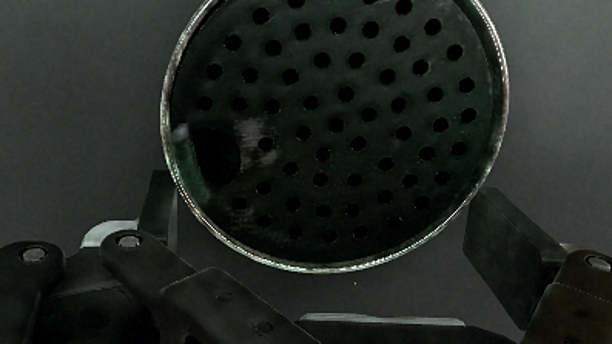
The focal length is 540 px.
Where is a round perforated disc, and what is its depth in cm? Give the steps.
Position in the image: (403, 202)
Opposite edges: (171, 109), (491, 109)
Size in pixels = 491 − 171 = 320 px
Physical size ≈ 8.3 cm
Distance from the camera = focal length × physical size ÷ size in pixels = 540 × 8.3 ÷ 320 = 14.0 cm
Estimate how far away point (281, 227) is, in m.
0.149
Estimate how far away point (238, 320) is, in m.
0.085
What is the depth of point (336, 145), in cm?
14.2
